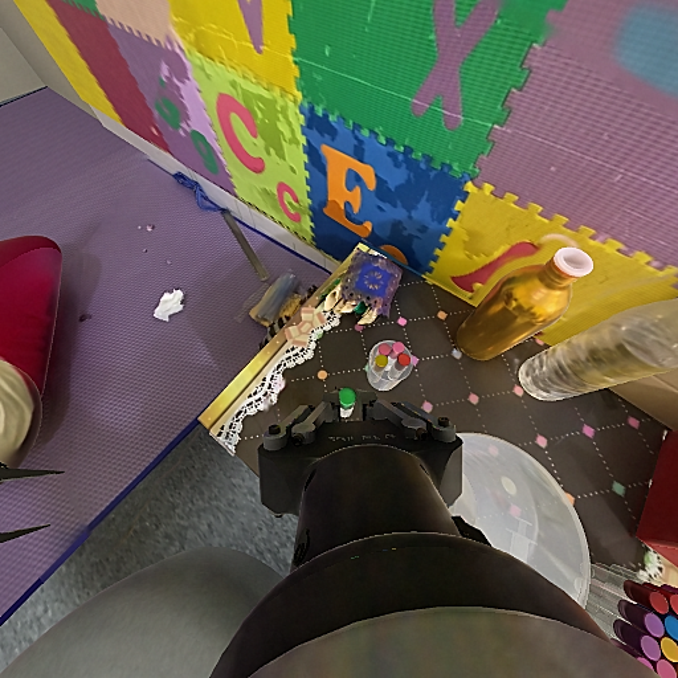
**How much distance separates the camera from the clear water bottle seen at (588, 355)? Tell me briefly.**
Estimated at 28.1 centimeters.

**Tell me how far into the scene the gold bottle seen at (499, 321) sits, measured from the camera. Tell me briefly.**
The gold bottle seen at (499, 321) sits about 31.1 centimeters away.

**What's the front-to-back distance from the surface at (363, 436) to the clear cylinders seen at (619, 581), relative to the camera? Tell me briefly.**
Approximately 13.6 centimeters.

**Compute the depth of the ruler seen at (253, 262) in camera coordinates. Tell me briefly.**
80.1 centimeters from the camera.

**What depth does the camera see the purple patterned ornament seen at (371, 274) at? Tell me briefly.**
Estimated at 43.5 centimeters.

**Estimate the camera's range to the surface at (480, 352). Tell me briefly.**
38.2 centimeters or so.

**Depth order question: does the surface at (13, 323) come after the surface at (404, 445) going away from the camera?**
Yes

